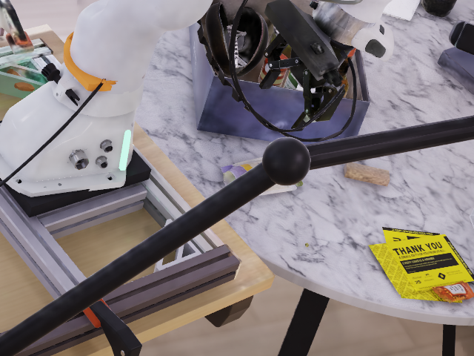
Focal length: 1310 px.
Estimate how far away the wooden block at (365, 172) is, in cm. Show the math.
True size ≈ 7.8 cm
Opposite edges: (343, 168), (389, 178)
Size in pixels = √((389 - 343)² + (178 - 168)²) = 47 px
Depth = focal length · true size / size in pixels = 1310 · 7.8 / 47 = 217.4 cm
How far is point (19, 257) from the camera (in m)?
1.784
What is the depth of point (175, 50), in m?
2.312
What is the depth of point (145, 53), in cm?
174.7
